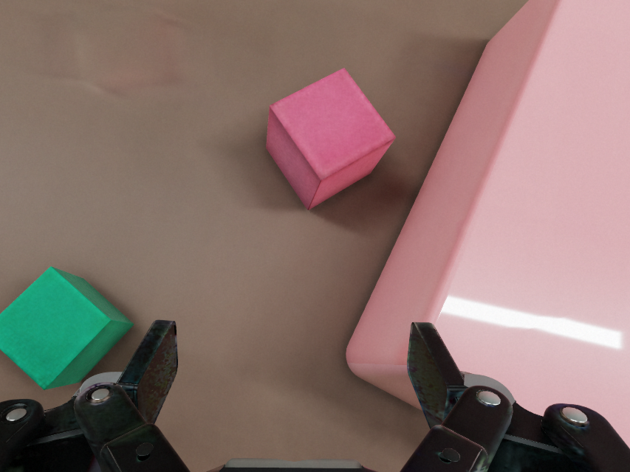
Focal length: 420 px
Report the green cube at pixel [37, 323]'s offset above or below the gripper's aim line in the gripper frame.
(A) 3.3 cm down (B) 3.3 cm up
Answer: (A) 3.3 cm down
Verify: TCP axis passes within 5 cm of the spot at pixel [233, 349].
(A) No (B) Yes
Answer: (A) No
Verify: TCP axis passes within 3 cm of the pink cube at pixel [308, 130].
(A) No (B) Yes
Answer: (A) No
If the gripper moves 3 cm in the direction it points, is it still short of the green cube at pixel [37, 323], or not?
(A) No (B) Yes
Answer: (B) Yes
